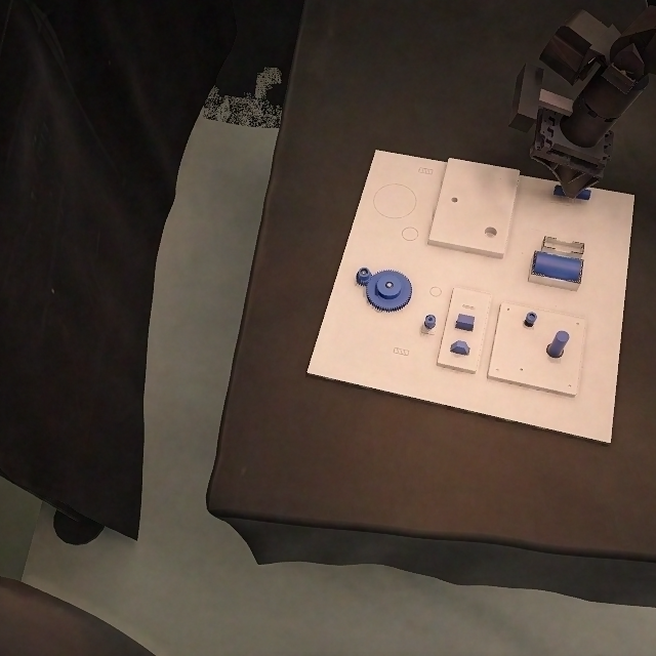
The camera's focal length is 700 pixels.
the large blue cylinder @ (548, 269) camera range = 927mm
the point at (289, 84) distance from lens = 1152mm
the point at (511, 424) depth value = 868mm
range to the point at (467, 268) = 967mm
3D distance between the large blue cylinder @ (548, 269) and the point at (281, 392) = 389mm
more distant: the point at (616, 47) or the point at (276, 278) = The point at (276, 278)
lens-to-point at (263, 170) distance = 2027mm
